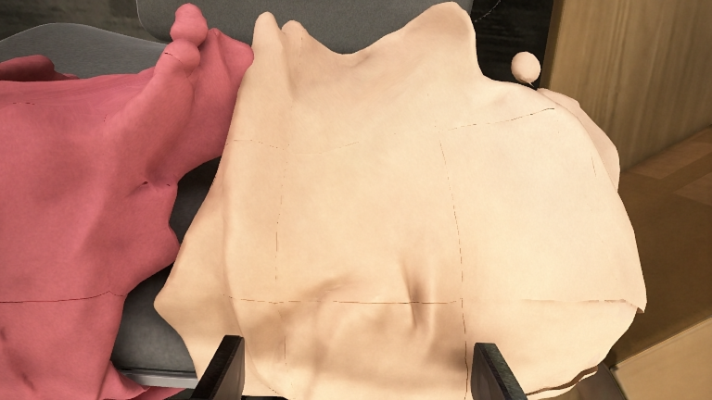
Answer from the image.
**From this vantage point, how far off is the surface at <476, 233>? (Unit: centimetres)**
17.3 cm

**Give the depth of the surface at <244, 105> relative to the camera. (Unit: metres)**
0.212 m

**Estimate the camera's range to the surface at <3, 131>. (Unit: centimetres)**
15.9 cm

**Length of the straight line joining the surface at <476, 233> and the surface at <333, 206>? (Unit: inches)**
2.4 in

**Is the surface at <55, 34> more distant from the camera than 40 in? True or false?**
false

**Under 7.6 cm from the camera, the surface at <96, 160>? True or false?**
false

